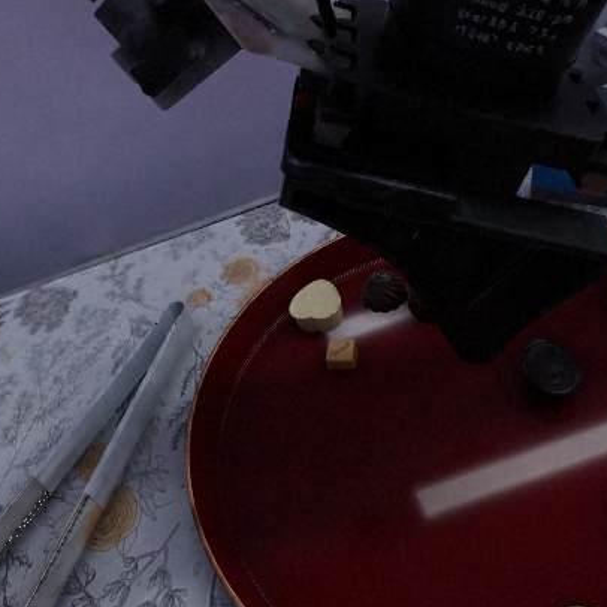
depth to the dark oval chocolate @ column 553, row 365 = 0.309 metres
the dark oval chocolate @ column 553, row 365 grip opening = 0.036 metres
